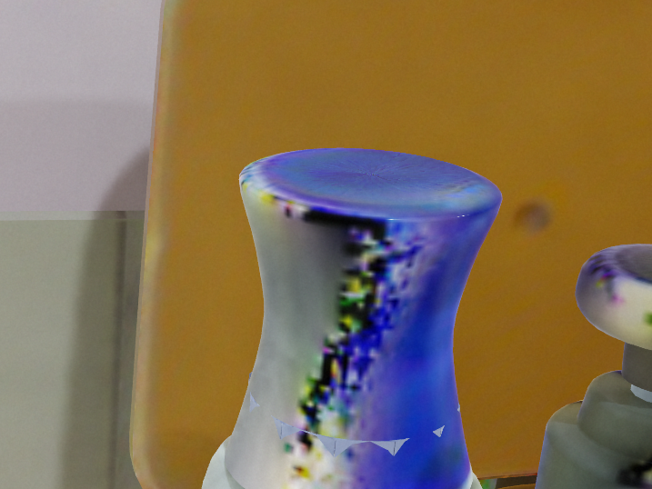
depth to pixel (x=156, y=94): 0.358 meters.
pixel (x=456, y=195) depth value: 0.234 meters.
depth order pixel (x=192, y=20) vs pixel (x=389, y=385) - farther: Pixel (x=192, y=20).
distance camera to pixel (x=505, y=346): 0.432 meters.
